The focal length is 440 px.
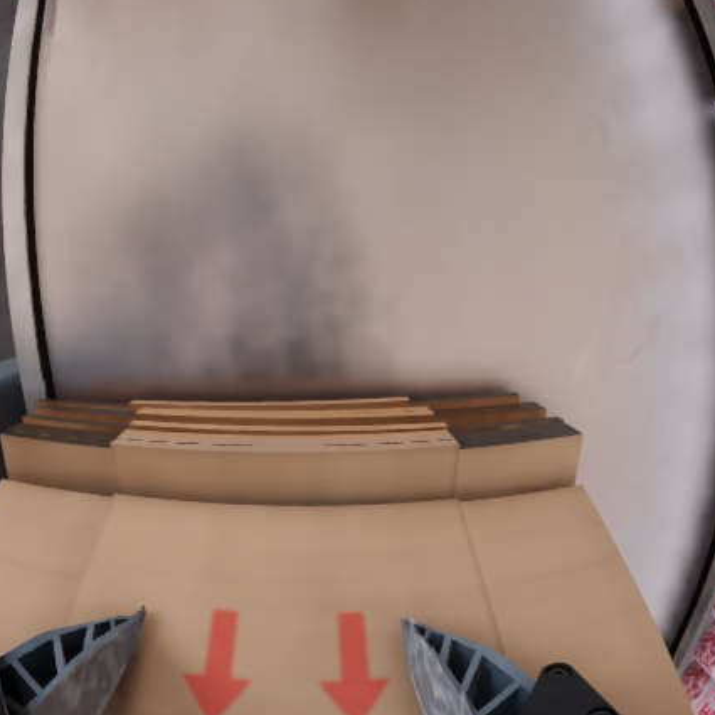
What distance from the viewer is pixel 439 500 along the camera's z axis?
173 millimetres

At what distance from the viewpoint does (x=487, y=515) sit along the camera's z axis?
16.6cm

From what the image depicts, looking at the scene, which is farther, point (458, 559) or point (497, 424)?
point (497, 424)

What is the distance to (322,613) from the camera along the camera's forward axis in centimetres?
12.8

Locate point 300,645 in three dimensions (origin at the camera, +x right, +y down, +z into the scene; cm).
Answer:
(-1.5, 9.1, 11.7)

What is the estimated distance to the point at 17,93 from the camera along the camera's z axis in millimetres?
171

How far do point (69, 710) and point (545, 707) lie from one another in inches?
4.01

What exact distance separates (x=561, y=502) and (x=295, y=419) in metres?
0.125

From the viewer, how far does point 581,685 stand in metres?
0.066

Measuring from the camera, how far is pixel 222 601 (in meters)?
0.127

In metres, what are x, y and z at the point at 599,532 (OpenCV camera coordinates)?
(0.101, 0.075, 0.156)

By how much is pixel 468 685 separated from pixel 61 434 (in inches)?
7.16

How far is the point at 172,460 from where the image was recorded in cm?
16.2

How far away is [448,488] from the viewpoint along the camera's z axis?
177 mm

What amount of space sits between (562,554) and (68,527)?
0.191 metres

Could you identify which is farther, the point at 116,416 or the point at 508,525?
the point at 116,416

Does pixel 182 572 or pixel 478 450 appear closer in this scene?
pixel 182 572
